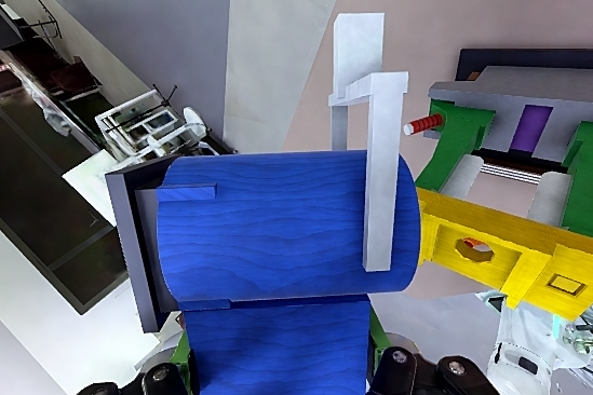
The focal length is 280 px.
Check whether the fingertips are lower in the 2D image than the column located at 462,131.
yes
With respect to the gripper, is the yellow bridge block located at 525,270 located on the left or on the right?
right
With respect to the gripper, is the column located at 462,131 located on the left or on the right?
right
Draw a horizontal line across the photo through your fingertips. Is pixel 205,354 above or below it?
below
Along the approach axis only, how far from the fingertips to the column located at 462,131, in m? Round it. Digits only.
0.17
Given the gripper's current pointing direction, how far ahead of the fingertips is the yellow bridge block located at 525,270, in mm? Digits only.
19
